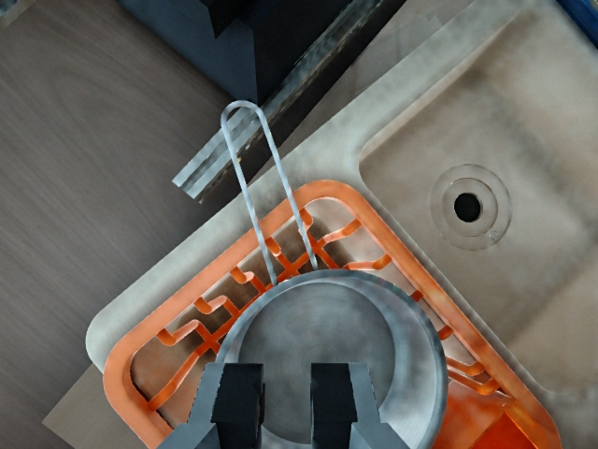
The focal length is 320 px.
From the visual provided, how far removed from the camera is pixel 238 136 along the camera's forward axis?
0.224 m

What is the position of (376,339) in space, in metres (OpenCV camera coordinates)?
(0.038, 0.057, 0.158)

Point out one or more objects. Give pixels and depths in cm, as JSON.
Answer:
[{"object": "orange dish rack", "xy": [518, 423], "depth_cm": 13.0}]

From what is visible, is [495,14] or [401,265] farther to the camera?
[495,14]

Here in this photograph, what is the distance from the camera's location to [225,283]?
0.182m

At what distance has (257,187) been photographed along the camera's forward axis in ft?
0.456

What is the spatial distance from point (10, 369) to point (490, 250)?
1.088 ft

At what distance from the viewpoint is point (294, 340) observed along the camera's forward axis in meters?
0.152

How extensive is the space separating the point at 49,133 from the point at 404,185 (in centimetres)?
25.6

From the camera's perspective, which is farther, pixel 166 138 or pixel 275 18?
pixel 166 138

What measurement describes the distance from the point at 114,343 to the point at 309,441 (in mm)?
101

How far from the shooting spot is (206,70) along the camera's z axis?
23.9 centimetres

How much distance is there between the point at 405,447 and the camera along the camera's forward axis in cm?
6.2

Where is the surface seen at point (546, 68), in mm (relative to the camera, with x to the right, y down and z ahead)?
(138, -87, 177)

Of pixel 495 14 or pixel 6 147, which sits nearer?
pixel 495 14

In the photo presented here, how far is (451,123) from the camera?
0.209 meters

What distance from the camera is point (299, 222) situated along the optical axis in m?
0.126

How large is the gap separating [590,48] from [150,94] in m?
0.273
